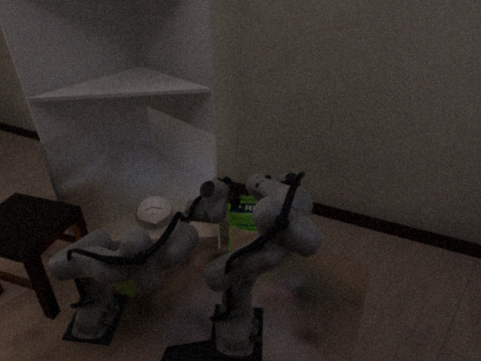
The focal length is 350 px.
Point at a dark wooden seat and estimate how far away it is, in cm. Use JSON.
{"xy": [10, 226], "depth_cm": 159.5}
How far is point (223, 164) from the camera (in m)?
2.347
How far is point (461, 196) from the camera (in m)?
1.720
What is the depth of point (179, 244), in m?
1.181
